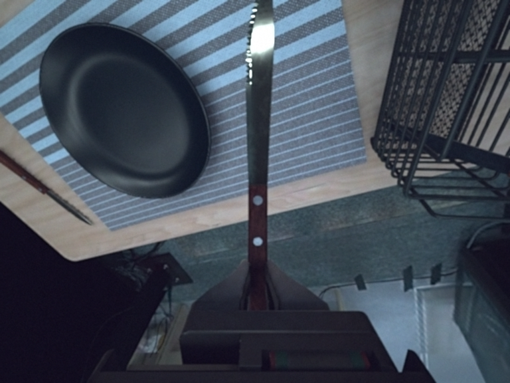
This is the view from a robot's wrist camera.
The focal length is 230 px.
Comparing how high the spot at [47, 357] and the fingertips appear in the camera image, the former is lower.
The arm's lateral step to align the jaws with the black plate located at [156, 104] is 12.1 cm left.
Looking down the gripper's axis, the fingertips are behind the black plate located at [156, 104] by 16.0 cm.
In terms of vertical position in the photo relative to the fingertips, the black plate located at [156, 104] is further up.
